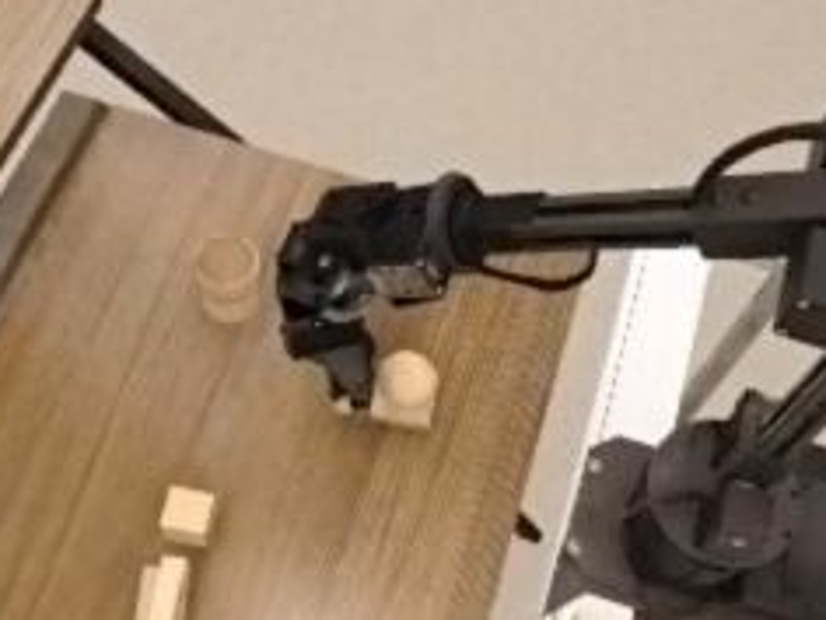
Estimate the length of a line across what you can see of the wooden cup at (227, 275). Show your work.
Real size ≈ 6.5 cm
Endpoints: (227, 235), (227, 321)
Size in the image = 321 - 235 = 86 px
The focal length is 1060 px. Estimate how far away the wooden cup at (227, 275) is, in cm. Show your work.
Depth = focal length · real size / size in the image = 1060 · 6.5 / 86 = 80.1 cm
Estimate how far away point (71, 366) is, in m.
0.771
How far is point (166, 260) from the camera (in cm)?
81.7
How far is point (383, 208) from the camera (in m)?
0.530
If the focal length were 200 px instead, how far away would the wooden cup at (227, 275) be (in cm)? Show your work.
Depth = focal length · real size / size in the image = 200 · 6.5 / 86 = 15.1 cm
